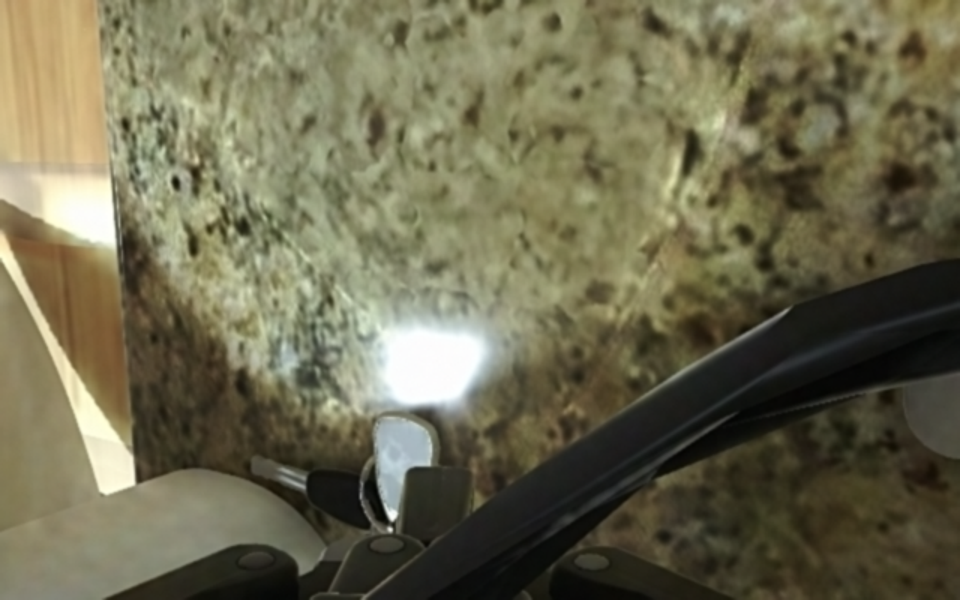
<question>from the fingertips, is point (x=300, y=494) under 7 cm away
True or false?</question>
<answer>False</answer>
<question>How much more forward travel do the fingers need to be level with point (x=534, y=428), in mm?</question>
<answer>Around 86 mm</answer>
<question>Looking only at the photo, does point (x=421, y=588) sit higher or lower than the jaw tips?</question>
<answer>Lower</answer>
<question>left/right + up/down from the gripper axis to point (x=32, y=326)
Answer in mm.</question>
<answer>Left: 237 mm, down: 55 mm</answer>
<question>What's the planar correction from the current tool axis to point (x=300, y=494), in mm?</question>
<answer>Left: 52 mm, down: 55 mm</answer>
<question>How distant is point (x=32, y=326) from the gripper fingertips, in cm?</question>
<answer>Around 44.6 cm</answer>
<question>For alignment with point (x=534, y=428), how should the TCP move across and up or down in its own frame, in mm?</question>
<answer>Right: 23 mm, down: 13 mm</answer>
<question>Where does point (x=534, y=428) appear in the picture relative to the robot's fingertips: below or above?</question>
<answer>Above</answer>
